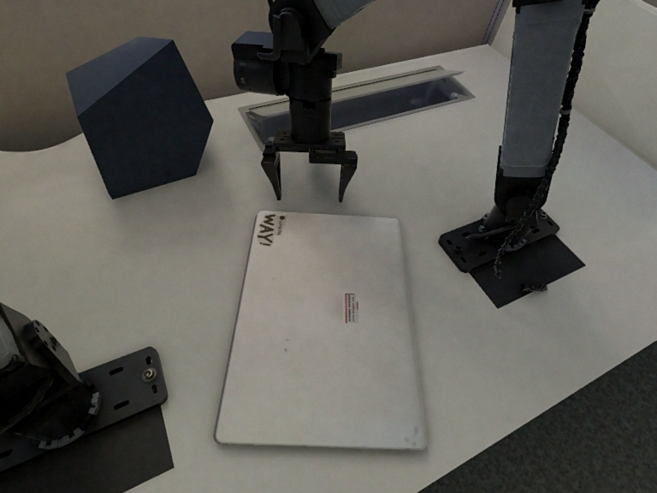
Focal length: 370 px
Planning a pinch grasp on the dark box: how wide is it?
Answer: 16.0 centimetres
What's the closed silver laptop's width?
Answer: 22.6 centimetres
From the camera, how far is the closed silver laptop?
Answer: 48.0 centimetres
Can you tell how far the dark box is from the camera?
Answer: 48.4 centimetres
